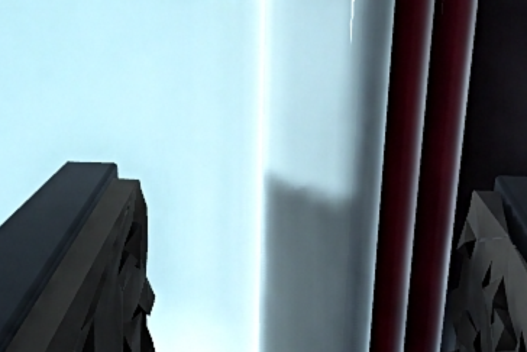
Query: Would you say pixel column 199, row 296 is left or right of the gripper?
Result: Left.
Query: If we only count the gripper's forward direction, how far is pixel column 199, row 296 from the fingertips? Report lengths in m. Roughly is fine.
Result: 0.03 m.
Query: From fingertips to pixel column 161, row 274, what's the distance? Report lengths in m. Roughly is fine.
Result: 0.04 m.
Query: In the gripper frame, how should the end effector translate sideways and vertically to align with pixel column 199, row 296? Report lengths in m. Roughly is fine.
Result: Left 0.01 m and down 0.01 m.
